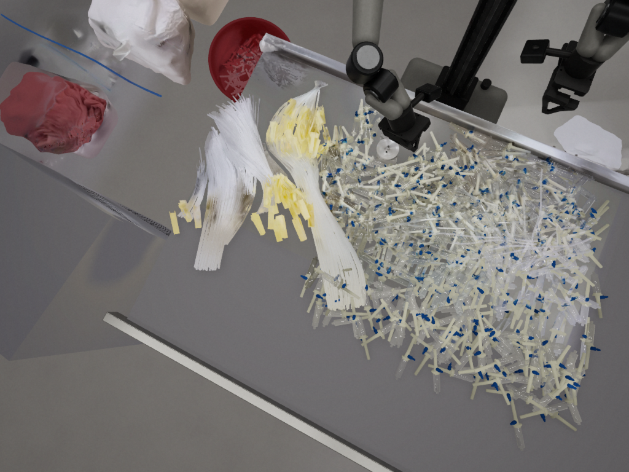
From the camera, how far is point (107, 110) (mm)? 1876
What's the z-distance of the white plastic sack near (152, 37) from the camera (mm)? 1638
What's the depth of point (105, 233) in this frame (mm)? 924
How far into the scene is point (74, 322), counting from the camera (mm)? 999
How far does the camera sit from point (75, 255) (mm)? 900
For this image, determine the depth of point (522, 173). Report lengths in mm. 914
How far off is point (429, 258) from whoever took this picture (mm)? 882
